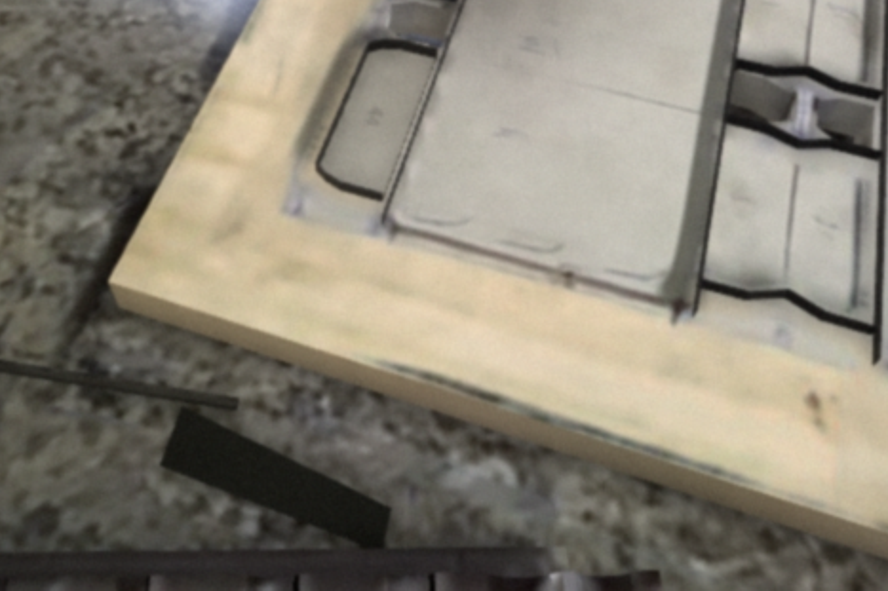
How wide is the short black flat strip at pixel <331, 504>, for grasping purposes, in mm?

16mm

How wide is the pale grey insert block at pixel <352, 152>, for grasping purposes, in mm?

27mm

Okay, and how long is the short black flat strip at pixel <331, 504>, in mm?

71mm

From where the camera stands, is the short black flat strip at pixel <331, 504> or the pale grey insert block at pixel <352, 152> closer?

the short black flat strip

